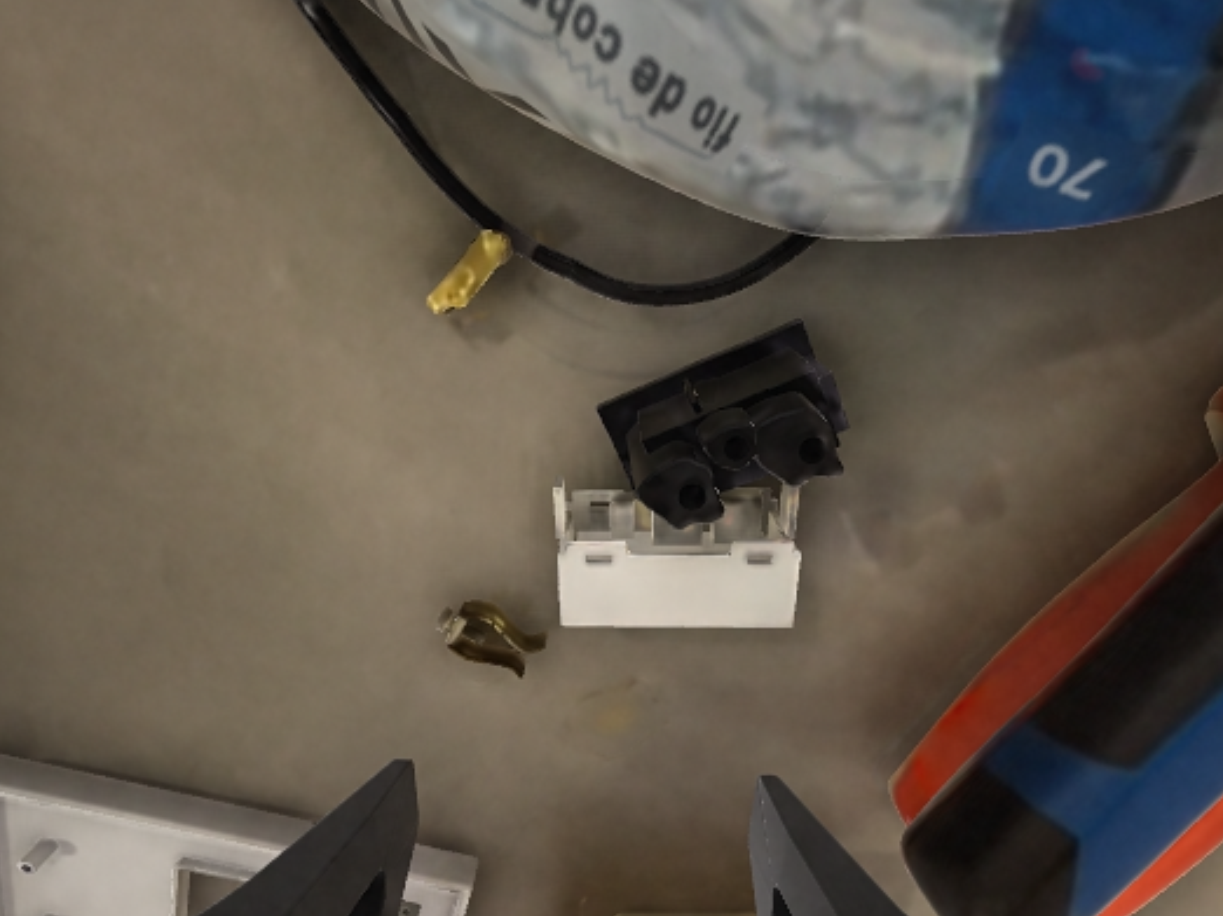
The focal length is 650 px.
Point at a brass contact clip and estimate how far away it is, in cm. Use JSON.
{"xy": [455, 636], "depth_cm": 13.7}
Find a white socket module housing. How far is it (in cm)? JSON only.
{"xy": [701, 582], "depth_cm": 11.6}
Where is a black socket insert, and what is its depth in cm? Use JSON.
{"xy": [786, 415], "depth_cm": 9.7}
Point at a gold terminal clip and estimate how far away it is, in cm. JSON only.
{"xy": [462, 275], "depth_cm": 10.7}
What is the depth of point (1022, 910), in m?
0.084
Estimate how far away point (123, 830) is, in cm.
16.6
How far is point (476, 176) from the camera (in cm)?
11.0
